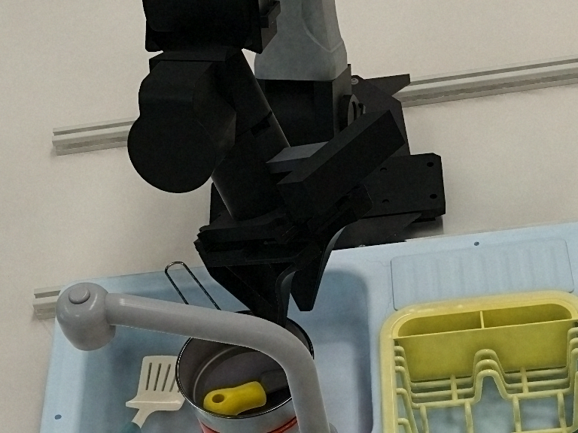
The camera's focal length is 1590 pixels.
how far is the yellow dish rack located at (485, 343) from the spatula located at (147, 397) in real life I'd say 10.3 inches.
depth of the yellow dish rack located at (485, 343) Roughly 44.1 inches.
Which is farther away in this picture, the spatula located at (147, 397) or the point at (180, 26)? The spatula located at (147, 397) is deeper.
dist the point at (369, 95) to the point at (10, 301)? Estimated: 14.5 inches.
Which sits closer to the camera, the point at (369, 95) or the point at (143, 291), in this frame? That would be the point at (143, 291).
What's the depth to the point at (465, 245)? Looks like 46.4 inches.
